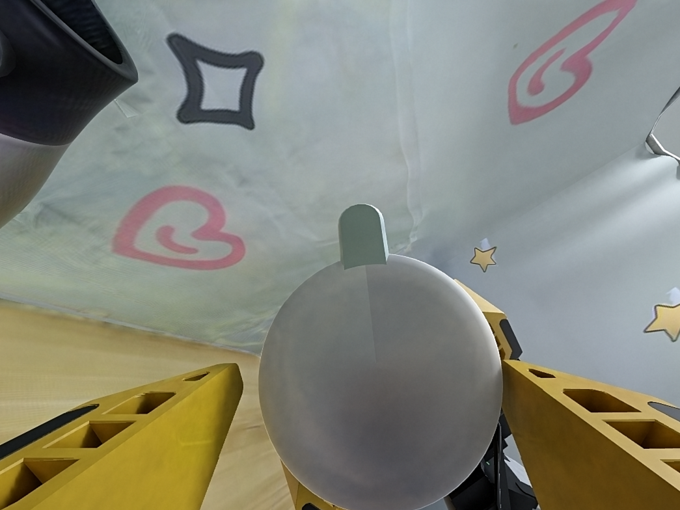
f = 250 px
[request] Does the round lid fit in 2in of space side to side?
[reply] No.
